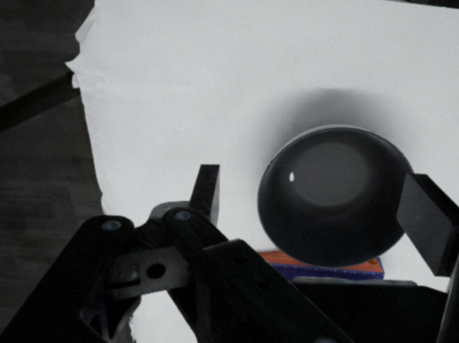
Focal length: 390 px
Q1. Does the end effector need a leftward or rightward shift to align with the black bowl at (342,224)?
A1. right

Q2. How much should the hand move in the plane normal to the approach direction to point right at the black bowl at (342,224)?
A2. right 0.094 m, then down 0.192 m

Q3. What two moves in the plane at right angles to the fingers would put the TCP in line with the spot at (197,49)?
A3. left 0.073 m, then up 0.022 m

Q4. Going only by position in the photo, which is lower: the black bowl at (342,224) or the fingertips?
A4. the black bowl at (342,224)

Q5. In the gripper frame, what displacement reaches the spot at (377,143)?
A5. right 0.119 m, then down 0.079 m, then forward 0.263 m

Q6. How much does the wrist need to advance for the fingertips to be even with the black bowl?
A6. 0.273 m

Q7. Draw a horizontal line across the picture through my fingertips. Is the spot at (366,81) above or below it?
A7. above

